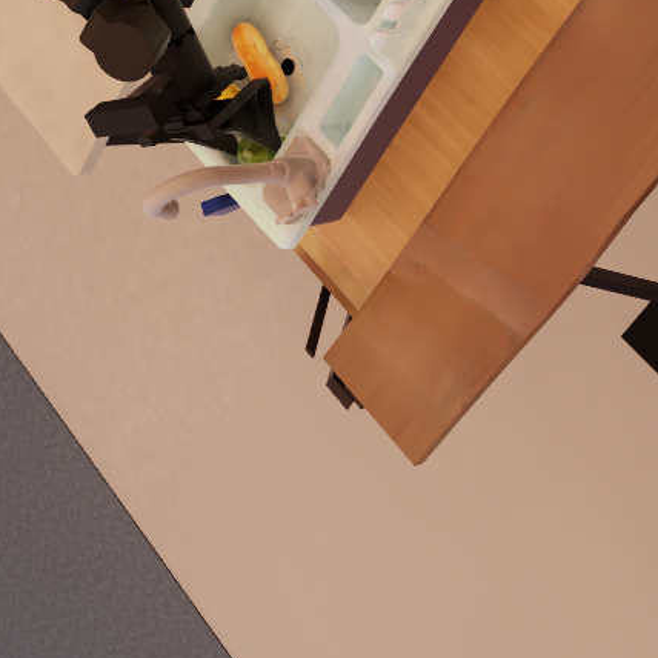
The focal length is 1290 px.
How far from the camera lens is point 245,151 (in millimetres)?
1305

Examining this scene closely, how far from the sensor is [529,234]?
3.695ft

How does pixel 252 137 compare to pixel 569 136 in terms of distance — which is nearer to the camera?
pixel 569 136

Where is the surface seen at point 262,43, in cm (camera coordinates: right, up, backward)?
(-7.0, 30.0, -134.3)

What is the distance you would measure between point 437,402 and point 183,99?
37.8cm

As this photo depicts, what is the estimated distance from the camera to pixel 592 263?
1.102 metres

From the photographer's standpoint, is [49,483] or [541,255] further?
[49,483]

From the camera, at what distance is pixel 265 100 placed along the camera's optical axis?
4.203 ft

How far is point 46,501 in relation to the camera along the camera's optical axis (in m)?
2.965

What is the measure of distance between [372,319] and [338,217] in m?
0.144

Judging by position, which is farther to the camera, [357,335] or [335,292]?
[335,292]

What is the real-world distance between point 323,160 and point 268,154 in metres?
0.084

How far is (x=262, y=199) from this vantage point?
131.6 cm

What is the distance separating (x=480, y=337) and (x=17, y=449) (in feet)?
6.718

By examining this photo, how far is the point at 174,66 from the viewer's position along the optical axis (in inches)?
47.85

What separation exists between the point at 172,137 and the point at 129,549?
1.679 m

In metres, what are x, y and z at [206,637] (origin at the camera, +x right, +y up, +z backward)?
(-0.252, -0.633, -2.677)

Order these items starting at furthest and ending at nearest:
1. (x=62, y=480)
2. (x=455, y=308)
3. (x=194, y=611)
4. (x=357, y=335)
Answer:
(x=62, y=480), (x=194, y=611), (x=357, y=335), (x=455, y=308)

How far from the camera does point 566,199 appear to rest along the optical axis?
3.604ft

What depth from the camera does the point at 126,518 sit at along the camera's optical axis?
2.791 meters

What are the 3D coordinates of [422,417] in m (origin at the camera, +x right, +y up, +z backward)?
(0.088, -0.084, -1.229)

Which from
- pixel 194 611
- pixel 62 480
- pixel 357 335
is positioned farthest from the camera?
pixel 62 480

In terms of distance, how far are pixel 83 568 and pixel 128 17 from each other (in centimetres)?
198.4
